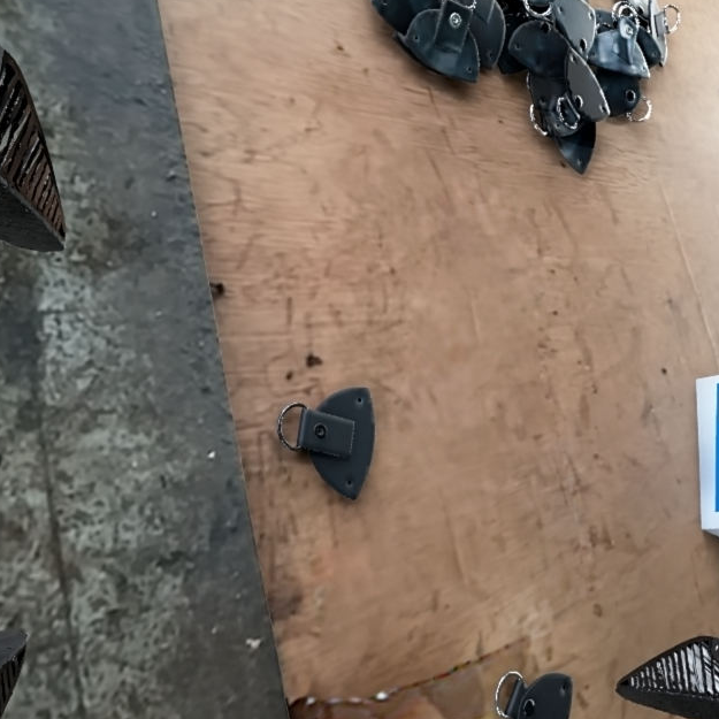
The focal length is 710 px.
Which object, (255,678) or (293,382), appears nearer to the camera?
(255,678)

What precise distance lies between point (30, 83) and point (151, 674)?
229 mm

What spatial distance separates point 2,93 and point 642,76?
1.548 ft

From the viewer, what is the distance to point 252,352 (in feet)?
1.037

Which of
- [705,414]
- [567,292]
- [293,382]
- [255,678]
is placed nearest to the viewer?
[255,678]

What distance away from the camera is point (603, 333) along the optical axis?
1.459 ft

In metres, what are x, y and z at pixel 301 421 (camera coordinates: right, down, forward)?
(-0.026, 0.027, 0.317)

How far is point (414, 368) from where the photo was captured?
14.25 inches

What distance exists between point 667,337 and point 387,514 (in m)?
0.255

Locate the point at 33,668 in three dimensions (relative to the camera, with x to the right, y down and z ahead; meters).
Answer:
(-0.108, 0.102, 0.237)

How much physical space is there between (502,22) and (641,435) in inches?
10.64

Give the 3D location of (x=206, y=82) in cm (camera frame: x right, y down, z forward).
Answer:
(-7.3, -13.3, 32.9)

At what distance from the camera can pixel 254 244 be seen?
327 mm

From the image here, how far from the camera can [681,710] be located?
319 mm

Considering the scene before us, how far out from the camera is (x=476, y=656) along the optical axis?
0.349 meters

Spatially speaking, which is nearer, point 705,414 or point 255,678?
point 255,678

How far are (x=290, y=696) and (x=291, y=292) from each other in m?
0.174

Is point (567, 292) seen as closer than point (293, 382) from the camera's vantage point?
No

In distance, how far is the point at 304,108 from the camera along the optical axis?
35.6 centimetres

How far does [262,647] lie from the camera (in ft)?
0.916

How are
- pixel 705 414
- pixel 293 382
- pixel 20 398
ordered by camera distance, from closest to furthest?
1. pixel 20 398
2. pixel 293 382
3. pixel 705 414

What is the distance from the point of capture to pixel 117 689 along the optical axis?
24.9 cm

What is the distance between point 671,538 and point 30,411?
372 millimetres
